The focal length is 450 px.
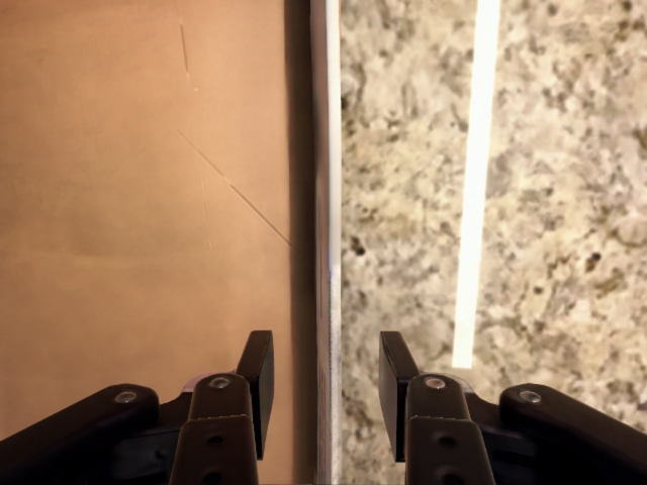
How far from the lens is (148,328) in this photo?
0.197 m

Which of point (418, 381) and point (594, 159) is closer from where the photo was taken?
point (418, 381)

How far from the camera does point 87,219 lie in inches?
7.52

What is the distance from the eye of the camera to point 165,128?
0.185 m

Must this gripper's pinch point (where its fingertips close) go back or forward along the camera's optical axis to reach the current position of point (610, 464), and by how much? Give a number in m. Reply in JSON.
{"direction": "back", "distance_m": 0.072}

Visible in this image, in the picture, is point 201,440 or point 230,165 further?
point 230,165

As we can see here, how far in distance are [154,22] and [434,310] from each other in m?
0.166

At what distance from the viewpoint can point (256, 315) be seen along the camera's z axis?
0.196 m

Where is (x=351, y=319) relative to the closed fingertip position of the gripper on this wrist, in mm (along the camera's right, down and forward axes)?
(12, -3, 54)

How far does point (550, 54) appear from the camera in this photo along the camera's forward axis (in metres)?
0.183

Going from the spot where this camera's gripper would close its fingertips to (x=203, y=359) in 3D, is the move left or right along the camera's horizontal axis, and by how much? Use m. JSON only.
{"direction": "left", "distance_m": 0.054}

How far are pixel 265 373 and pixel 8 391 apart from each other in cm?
15.3

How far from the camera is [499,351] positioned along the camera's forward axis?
0.661 feet

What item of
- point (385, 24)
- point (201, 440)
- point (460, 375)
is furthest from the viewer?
point (460, 375)

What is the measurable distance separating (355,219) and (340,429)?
0.274ft

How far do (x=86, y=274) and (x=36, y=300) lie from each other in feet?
0.083

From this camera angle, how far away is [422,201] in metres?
0.192

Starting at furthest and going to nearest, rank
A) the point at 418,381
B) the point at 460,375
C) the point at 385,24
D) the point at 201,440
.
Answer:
the point at 460,375
the point at 385,24
the point at 418,381
the point at 201,440

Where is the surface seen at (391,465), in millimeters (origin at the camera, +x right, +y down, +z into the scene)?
(32, 104, 210)

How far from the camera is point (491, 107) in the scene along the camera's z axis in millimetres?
186

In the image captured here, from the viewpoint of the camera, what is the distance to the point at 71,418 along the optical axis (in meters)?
0.084

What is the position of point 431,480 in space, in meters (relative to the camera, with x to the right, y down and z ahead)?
(0.014, 0.032, 0.061)

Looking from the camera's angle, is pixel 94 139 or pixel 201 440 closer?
pixel 201 440

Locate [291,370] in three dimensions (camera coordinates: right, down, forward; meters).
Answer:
(-0.014, 0.057, 0.200)

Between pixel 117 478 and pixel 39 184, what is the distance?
14.6 centimetres

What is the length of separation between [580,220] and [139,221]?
0.617ft

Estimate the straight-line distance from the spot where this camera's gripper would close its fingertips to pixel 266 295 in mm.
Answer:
57
